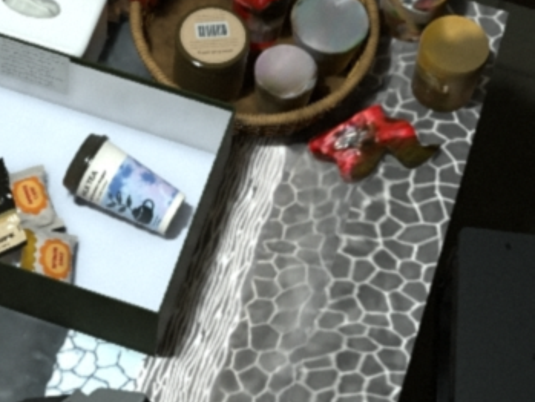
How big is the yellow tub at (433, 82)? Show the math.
Actual size ≈ 12.5 cm
Edge pixels: (430, 108), (466, 18)
Size in pixels = √((466 − 430)² + (108 − 18)²) = 97 px
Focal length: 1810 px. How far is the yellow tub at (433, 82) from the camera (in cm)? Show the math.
Depth = focal length × actual size ÷ size in pixels = 1810 × 12.5 ÷ 97 = 233.2 cm
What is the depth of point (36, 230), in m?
2.148
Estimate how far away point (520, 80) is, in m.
2.831
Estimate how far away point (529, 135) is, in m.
2.780
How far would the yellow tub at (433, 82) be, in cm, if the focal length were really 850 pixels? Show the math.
Depth = focal length × actual size ÷ size in pixels = 850 × 12.5 ÷ 97 = 109.5 cm
